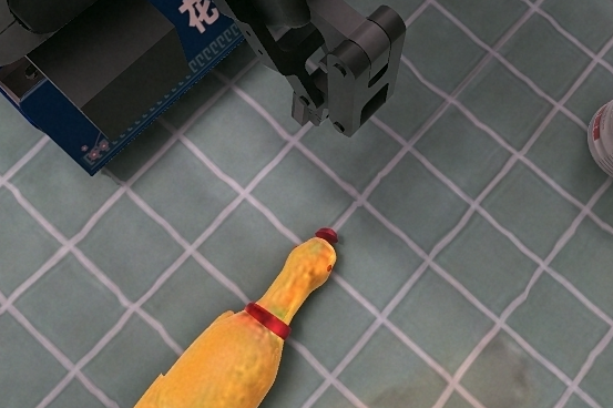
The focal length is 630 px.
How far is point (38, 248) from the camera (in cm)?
31.6
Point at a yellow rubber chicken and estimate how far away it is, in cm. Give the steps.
Location: (208, 398)
Edge pixels: (197, 338), (261, 401)
Size in the image = √((261 − 197)² + (401 − 338)²) = 90 px
Physical size ≈ 4.1 cm
Distance from the camera = focal length × physical size ÷ size in the image = 630 × 4.1 ÷ 90 = 28.7 cm
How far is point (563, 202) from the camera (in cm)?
34.2
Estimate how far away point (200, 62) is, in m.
0.32
